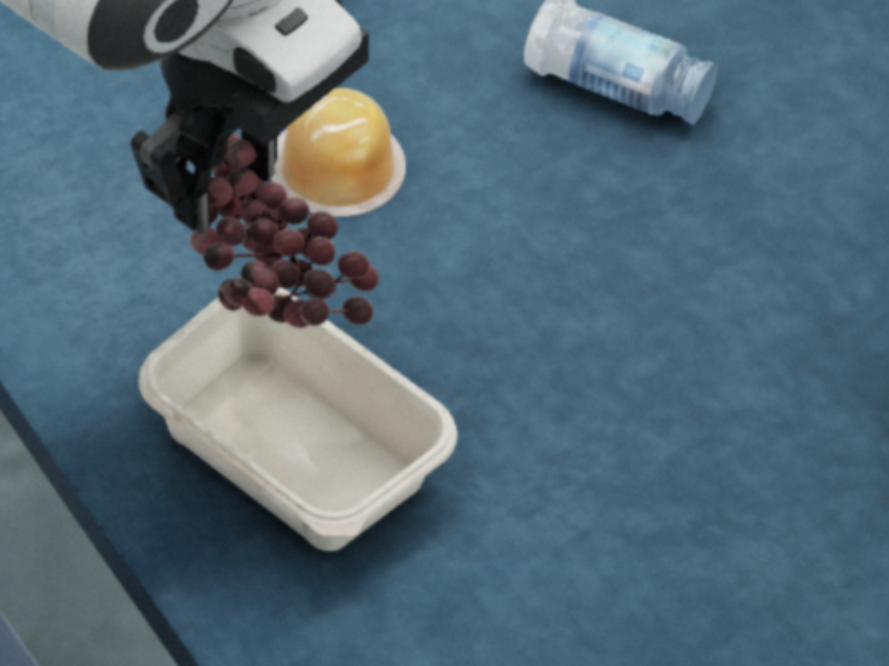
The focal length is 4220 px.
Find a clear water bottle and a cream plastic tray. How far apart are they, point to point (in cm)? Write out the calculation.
Clear water bottle: pixel (605, 48), depth ≈ 283.7 cm
Cream plastic tray: pixel (249, 382), depth ≈ 270.9 cm
Gap across the image ≈ 32.7 cm
Depth gap = 283.7 - 270.9 = 12.8 cm
Straight-line distance = sqrt(gap across the image^2 + depth gap^2) = sqrt(32.7^2 + 12.8^2) = 35.1 cm
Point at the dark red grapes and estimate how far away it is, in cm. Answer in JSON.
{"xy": [259, 212], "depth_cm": 261.7}
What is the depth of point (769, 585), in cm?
259.3
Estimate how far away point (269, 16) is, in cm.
244.2
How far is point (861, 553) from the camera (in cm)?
260.8
